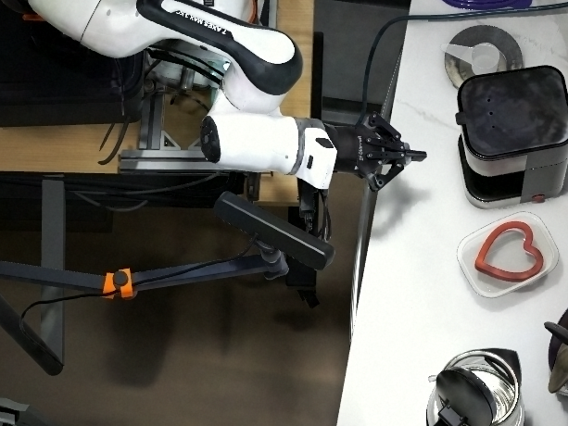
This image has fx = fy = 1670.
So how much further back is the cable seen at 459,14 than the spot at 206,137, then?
approximately 1.3 feet
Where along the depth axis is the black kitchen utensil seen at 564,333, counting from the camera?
approximately 7.8 feet
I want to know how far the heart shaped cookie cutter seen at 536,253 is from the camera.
approximately 8.9 feet
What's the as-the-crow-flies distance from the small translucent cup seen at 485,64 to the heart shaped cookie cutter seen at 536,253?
approximately 1.2 feet
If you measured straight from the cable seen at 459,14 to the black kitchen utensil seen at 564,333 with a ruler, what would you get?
approximately 2.4 feet
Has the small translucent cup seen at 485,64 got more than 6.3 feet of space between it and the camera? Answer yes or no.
yes
